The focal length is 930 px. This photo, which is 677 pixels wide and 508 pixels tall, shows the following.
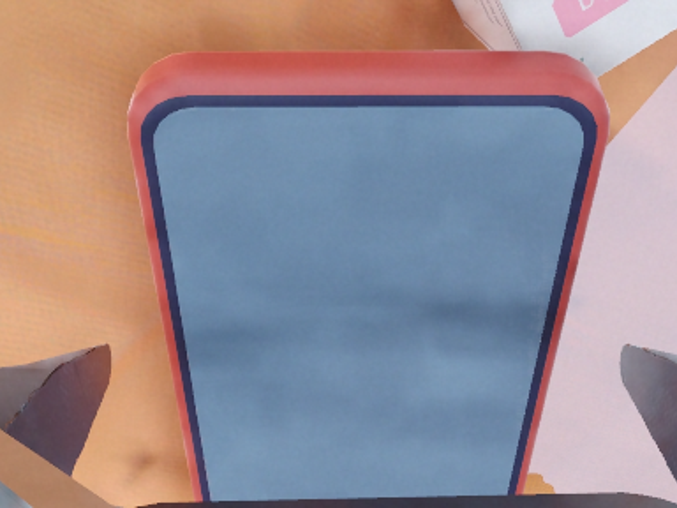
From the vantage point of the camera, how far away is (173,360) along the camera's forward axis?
0.605ft

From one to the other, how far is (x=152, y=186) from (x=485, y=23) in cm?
6.4

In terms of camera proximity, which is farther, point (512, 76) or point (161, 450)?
point (161, 450)

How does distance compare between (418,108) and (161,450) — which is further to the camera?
(161,450)

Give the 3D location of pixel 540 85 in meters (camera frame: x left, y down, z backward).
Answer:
(-0.031, -0.026, -0.142)

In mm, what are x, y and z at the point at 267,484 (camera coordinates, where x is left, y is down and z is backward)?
(16, 53, -212)

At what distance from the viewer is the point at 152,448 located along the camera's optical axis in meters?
0.229

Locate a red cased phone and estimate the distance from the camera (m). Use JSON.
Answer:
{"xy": [344, 235], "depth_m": 0.162}

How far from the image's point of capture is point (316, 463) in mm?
207

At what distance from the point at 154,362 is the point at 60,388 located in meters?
0.068

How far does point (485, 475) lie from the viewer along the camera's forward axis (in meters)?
0.210

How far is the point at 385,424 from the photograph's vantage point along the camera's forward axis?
19.7 centimetres

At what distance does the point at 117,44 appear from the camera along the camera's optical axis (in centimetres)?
17.3

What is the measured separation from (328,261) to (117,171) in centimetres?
5.1

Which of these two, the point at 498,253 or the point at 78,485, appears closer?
the point at 78,485

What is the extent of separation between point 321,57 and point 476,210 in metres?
0.037

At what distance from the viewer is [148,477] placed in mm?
234

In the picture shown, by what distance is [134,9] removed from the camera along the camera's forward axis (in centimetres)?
17.1
